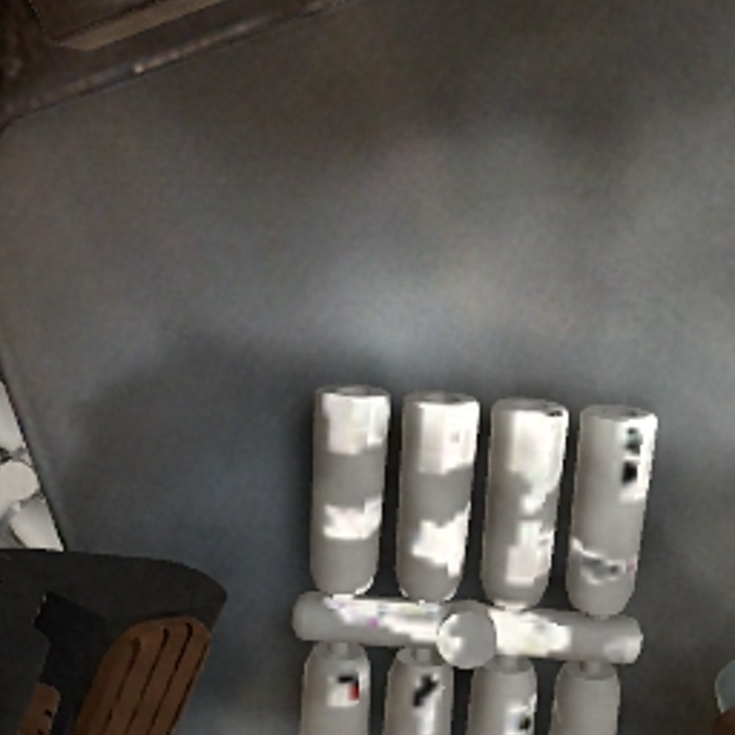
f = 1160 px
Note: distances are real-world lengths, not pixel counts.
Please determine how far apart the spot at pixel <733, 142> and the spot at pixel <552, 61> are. Roughly 2.4 centimeters
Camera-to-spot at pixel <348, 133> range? Roughly 14.6 centimeters
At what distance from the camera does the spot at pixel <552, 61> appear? Roughly 14.2 centimeters
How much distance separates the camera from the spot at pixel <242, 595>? Roughly 15.8 centimeters
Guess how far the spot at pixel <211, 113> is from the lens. Roughly 14.7 centimeters
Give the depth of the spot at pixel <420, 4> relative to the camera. Roughly 14.2 centimeters
